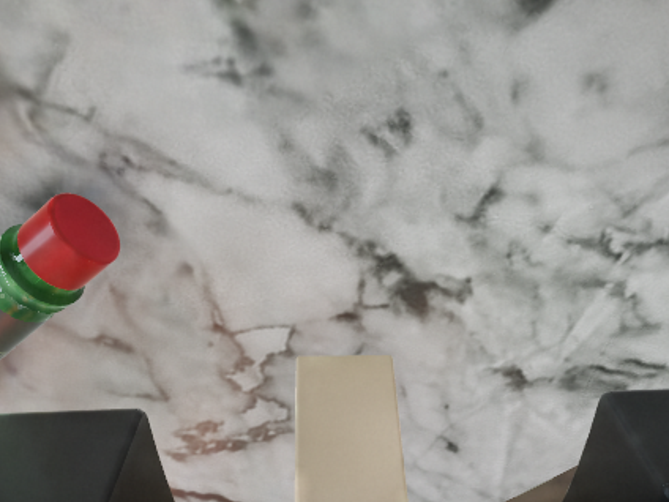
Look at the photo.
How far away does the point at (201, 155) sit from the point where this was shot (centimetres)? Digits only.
21.4
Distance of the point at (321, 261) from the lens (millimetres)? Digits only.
233
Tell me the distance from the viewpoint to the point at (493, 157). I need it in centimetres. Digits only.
21.3
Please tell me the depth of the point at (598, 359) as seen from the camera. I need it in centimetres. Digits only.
25.3
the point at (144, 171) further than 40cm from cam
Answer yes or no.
no
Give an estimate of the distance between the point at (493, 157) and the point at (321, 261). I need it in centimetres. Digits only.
6.2
